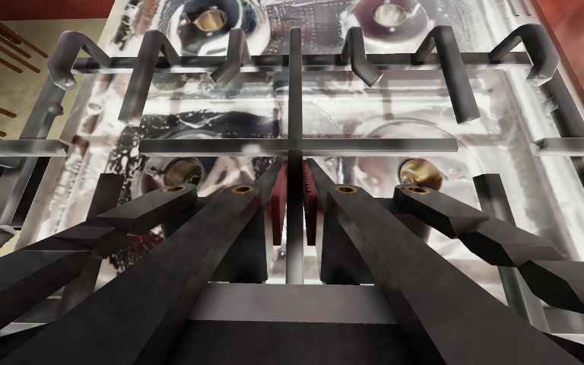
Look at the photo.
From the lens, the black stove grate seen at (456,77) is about 128 mm away.
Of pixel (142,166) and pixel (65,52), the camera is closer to pixel (65,52).
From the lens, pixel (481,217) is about 34 mm away.
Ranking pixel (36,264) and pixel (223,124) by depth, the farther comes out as pixel (223,124).
